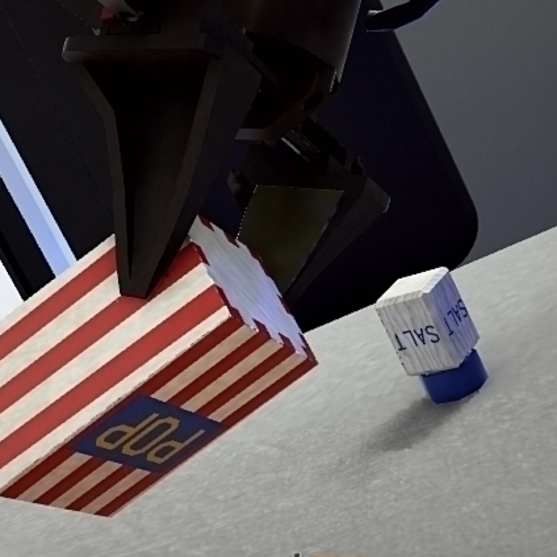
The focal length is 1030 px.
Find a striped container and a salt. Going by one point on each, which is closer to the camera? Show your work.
Striped container: pixel (162, 380), depth ≈ 31.8 cm
Salt: pixel (444, 343), depth ≈ 57.1 cm
Compare the depths: 31.8 < 57.1
Closer to the camera: striped container
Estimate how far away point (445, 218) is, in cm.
173.5
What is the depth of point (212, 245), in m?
0.335
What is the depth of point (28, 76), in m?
2.104
